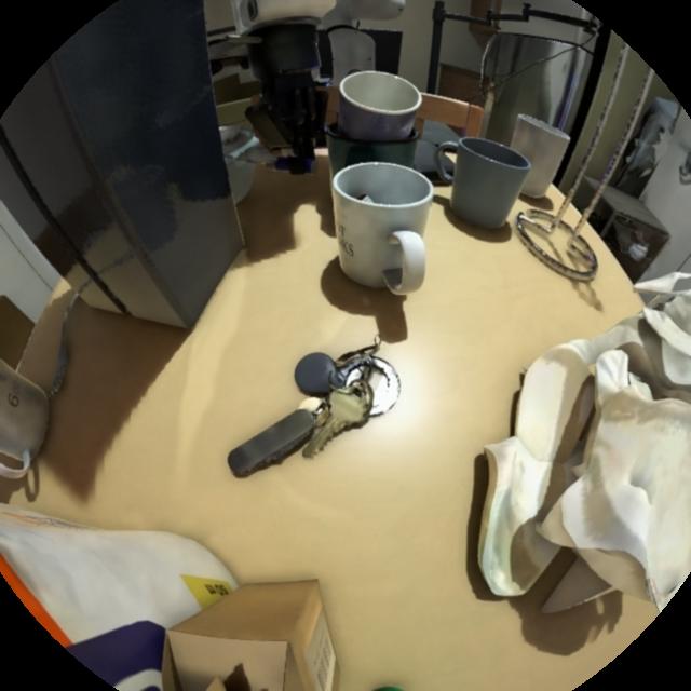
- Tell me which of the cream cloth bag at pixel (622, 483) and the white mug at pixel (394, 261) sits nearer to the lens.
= cream cloth bag
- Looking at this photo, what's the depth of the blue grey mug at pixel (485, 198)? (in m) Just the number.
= 0.259
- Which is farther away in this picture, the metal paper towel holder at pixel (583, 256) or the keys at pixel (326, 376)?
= metal paper towel holder
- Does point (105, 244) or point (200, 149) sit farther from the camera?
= point (200, 149)
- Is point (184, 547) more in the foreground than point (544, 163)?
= yes
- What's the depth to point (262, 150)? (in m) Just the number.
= 0.278
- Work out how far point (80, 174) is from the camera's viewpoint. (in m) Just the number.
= 0.084
